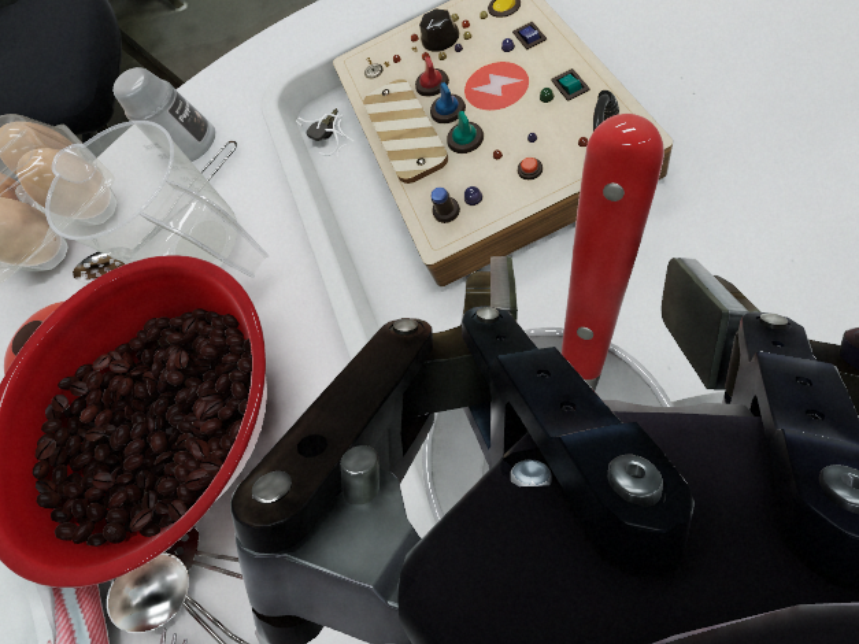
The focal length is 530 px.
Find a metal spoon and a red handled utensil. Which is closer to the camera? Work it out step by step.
Metal spoon: at (159, 602), depth ≈ 26.5 cm
Red handled utensil: at (624, 214), depth ≈ 13.2 cm
Compare the depths: 13.2 < 26.5
Answer: red handled utensil
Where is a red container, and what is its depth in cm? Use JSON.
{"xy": [18, 419], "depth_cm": 29.1}
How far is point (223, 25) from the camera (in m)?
1.826
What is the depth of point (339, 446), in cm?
8.4
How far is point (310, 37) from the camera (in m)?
0.462
